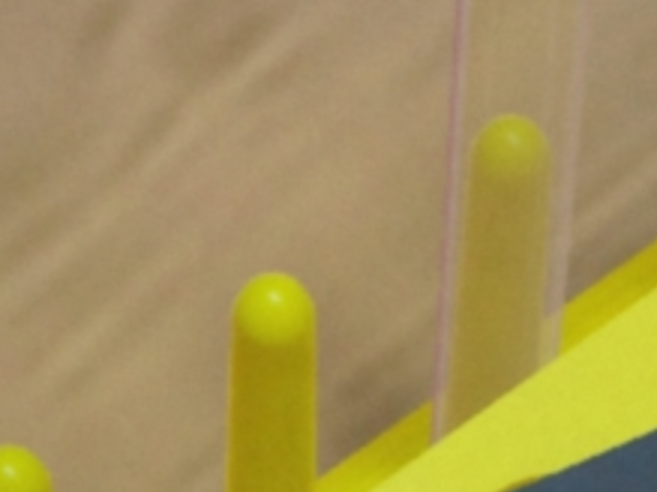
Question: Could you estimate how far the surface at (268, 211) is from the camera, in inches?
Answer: Roughly 26.4 in

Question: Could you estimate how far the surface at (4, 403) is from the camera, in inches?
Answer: Roughly 25.8 in

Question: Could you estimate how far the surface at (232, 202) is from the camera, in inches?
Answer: Roughly 26.5 in

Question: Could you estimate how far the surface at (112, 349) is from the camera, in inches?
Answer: Roughly 26.0 in

